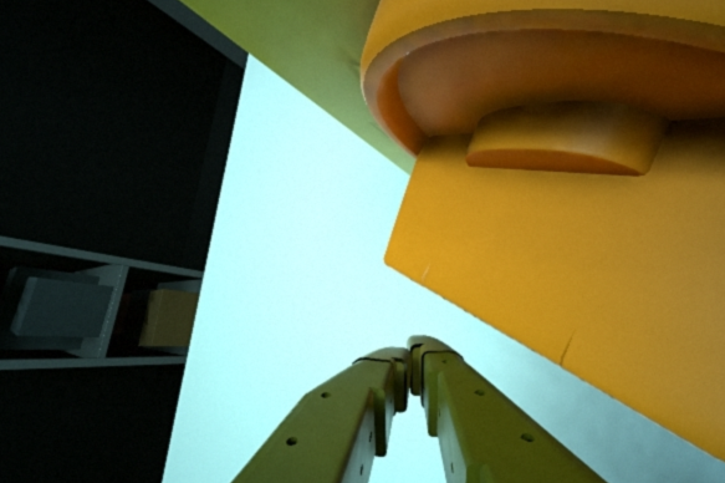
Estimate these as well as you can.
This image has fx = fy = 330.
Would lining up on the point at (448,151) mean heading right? yes
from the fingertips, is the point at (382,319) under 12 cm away no
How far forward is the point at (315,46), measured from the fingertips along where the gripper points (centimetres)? Roughly 2.3 cm.
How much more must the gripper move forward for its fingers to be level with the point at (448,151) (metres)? Looks like 0.018 m.
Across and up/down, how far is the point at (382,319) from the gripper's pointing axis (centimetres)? Move 0.9 cm to the right and 9.6 cm down.
